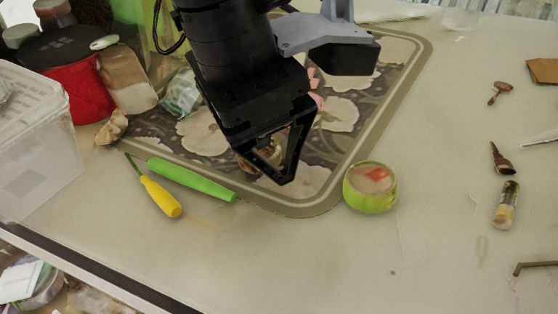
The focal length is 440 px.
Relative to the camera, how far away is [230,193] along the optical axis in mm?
432

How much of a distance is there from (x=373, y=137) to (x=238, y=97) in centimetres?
24.4

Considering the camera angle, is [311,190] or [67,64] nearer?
[311,190]

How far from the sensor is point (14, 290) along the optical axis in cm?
58.2

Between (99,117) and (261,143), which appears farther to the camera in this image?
(99,117)

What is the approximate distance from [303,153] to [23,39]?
34.9cm

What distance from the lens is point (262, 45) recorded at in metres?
0.292

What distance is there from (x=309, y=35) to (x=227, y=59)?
0.198 feet

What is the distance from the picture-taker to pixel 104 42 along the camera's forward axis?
1.642ft

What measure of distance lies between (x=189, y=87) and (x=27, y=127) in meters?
0.195

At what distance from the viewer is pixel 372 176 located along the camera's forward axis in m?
0.423

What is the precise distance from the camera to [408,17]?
2.312 ft

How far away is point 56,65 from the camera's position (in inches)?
18.67

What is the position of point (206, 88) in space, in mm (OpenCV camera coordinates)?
(-50, -47, 305)

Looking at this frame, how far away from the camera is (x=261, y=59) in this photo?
0.296 meters

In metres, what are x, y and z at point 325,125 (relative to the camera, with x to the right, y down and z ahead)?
(0.053, -0.037, 0.514)

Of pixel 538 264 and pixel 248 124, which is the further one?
pixel 538 264
